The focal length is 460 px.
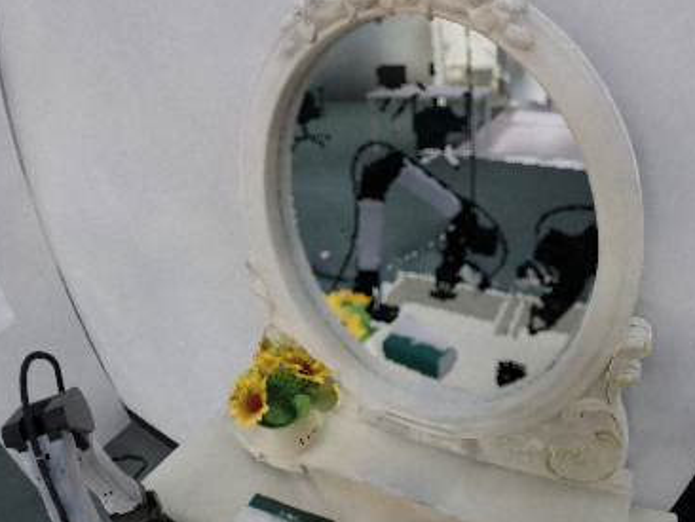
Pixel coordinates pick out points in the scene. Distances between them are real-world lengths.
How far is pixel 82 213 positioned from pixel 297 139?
927 millimetres

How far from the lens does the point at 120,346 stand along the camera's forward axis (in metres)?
1.539

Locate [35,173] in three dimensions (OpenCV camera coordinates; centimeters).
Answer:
(-108.6, -28.4, 132.3)

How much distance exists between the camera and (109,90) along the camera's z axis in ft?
2.822

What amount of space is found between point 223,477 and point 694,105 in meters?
0.979

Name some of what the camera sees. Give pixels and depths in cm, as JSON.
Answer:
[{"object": "sunflowers", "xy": [259, 393], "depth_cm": 72.6}, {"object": "white framed oval mirror", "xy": [471, 236], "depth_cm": 54.6}]

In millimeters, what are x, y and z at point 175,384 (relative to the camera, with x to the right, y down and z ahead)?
(-557, 403, 1391)

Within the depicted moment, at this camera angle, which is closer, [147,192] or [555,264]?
[555,264]

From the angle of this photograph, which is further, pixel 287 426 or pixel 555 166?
pixel 287 426

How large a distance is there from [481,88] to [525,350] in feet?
1.140

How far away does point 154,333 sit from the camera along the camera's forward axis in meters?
1.280

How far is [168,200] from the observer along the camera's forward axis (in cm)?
91.2

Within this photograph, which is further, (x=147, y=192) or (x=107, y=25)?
(x=147, y=192)

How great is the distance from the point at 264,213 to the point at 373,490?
0.539 m

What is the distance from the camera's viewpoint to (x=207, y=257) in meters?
0.925

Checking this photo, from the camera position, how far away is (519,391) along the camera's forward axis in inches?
24.35

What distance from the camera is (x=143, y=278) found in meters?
1.149

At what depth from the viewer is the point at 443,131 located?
0.500m
